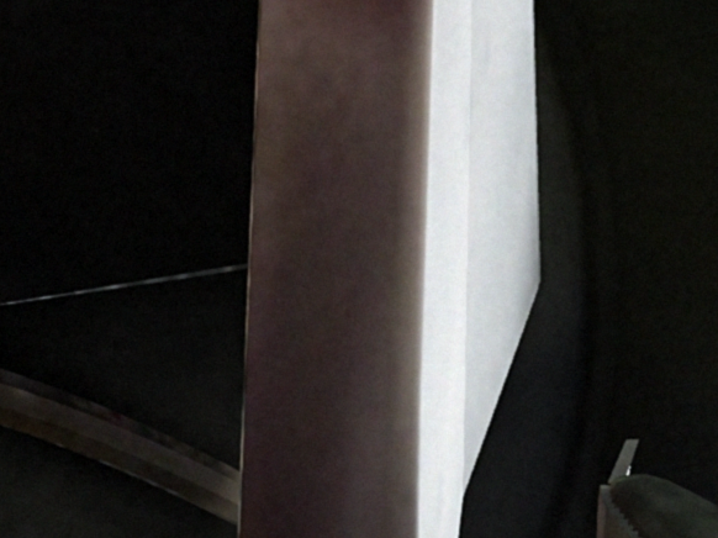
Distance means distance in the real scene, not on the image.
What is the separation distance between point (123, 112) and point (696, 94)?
155 millimetres

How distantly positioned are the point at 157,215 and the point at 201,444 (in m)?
0.062

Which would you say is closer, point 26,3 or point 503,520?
point 26,3

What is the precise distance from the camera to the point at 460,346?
144mm

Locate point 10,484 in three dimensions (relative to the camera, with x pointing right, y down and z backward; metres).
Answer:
(-0.046, 0.028, -0.171)

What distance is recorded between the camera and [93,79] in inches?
4.88

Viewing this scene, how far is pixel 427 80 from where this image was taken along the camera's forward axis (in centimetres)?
6.4

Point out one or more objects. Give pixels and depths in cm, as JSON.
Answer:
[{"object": "long thin plate", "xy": [434, 116], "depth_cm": 10.3}]

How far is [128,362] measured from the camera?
185mm

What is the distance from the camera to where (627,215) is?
0.842 feet

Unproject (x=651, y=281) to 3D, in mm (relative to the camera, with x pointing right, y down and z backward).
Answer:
(59, 3, -253)

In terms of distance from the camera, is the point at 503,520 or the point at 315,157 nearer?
the point at 315,157

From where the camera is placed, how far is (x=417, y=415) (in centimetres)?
6.4

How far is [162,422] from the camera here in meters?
0.187

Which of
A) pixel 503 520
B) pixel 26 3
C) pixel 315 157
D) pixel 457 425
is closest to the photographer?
pixel 315 157

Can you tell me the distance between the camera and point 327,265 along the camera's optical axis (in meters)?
0.063

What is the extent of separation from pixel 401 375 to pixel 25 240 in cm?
9.7
